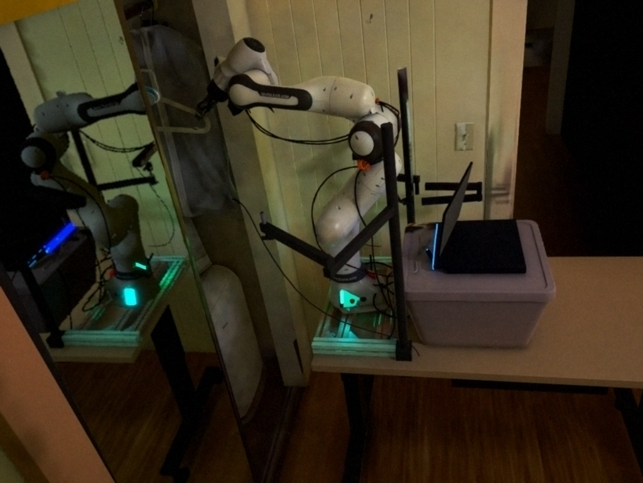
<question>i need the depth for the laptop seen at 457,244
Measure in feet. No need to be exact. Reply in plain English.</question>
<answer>The depth is 5 feet.</answer>
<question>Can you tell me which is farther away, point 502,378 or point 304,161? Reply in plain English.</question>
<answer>Point 304,161, I'd say.</answer>
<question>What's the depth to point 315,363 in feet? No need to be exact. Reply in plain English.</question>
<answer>Depth: 6 feet.</answer>
